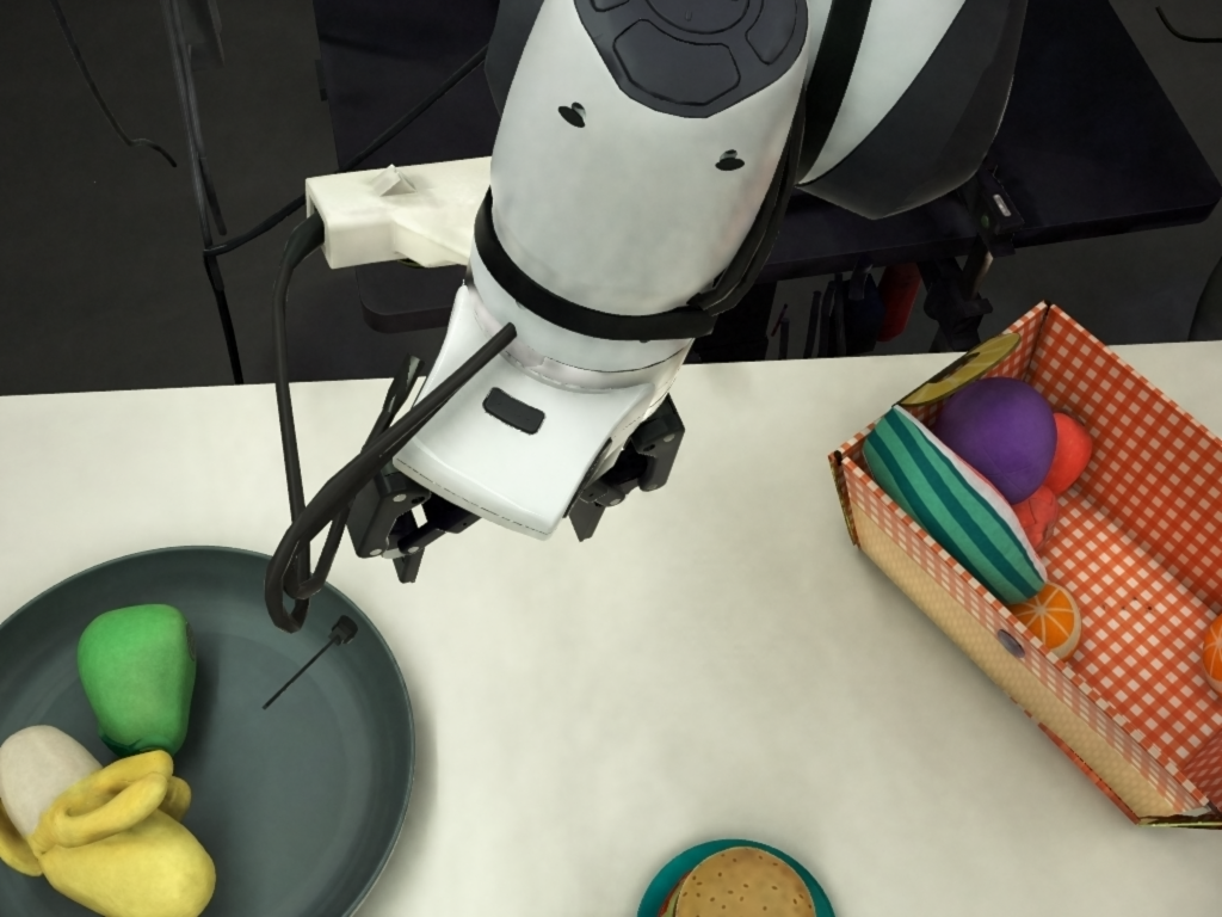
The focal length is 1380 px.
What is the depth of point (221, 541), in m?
0.810
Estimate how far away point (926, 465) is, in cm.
72.5
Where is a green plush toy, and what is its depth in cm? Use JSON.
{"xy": [147, 697], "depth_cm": 69.9}
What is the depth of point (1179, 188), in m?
0.961
